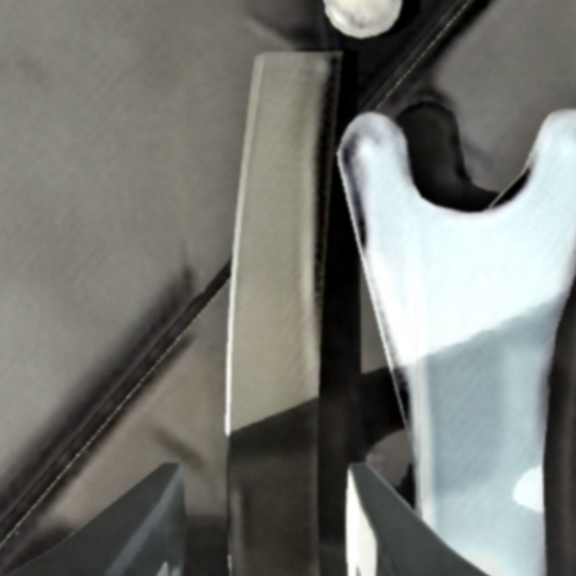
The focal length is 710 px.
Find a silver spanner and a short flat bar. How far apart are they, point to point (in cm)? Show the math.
Silver spanner: pixel (478, 447), depth ≈ 11.1 cm
Short flat bar: pixel (304, 128), depth ≈ 11.8 cm
Gap in the image plane ≈ 5.8 cm
Depth gap = 11.8 - 11.1 = 0.7 cm
Straight-line distance = √(gap in the image plane² + depth gap²) = √(5.8² + 0.7²) = 5.8 cm
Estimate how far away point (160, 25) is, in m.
0.123
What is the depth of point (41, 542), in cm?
11.7
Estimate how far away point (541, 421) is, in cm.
11.1
